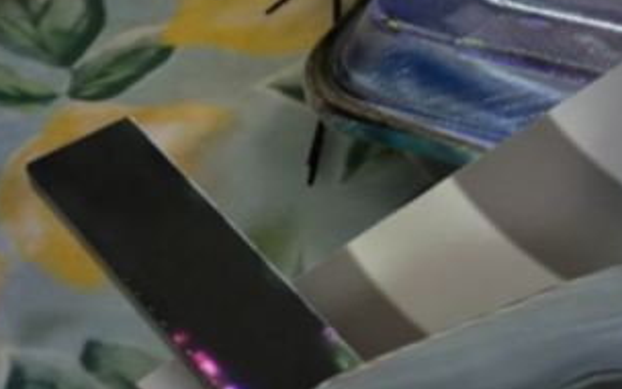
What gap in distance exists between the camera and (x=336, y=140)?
2.321 ft

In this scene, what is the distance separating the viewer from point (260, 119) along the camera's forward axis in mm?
715

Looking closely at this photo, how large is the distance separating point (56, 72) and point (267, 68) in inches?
2.38

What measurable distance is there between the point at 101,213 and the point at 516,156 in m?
0.07

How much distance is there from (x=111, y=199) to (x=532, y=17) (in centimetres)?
17.8

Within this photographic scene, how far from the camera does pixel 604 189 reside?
46.9 cm

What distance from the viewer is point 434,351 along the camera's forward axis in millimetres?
374

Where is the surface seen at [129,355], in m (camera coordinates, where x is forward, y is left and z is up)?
(0.659, 0.043, -0.038)

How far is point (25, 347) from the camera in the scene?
66.7 cm

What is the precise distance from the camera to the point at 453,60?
2.083 ft

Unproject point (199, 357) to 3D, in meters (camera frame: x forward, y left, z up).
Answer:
(0.448, 0.018, -0.026)

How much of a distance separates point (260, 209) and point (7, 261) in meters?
0.06

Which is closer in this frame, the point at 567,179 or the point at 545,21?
the point at 567,179

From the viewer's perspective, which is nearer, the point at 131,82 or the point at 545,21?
the point at 545,21

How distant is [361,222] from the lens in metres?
0.68

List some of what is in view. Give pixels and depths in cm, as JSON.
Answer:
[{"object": "black slab", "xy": [250, 373], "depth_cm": 44.2}]

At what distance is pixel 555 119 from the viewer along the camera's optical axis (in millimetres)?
487
